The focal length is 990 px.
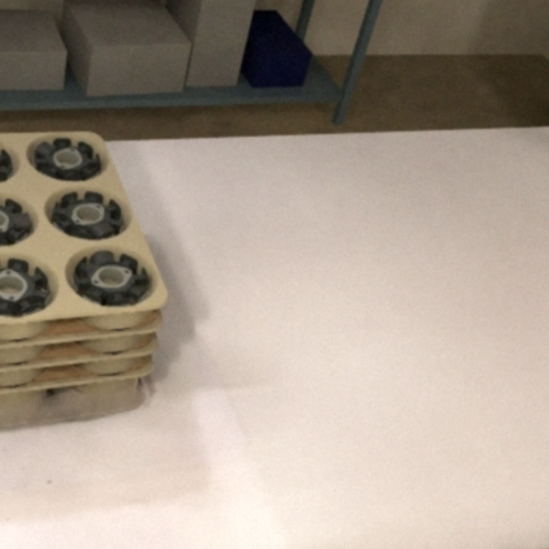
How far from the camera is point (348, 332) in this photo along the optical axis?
54.95 inches

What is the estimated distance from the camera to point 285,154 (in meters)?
1.705

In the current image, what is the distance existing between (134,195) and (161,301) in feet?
1.515

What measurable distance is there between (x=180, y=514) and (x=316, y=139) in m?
0.855

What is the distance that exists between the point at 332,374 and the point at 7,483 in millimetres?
458

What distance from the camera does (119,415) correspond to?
118.7 cm

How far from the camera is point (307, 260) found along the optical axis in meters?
1.497

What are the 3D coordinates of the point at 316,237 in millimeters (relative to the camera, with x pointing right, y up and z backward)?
(66, 58, -1546)

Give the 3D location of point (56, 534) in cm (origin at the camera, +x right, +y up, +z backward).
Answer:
(-23.4, -27.8, -104.6)

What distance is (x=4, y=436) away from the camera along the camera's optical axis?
1.125 m

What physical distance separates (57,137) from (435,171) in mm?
748

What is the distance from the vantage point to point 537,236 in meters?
1.690

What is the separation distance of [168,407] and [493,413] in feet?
1.461

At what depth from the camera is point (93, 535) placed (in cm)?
105.5

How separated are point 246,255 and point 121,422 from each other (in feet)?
1.264

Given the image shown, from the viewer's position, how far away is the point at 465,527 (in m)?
1.182

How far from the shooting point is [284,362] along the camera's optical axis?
132.1 cm

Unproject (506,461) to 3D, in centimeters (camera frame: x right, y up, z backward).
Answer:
(29.8, -24.0, -127.9)
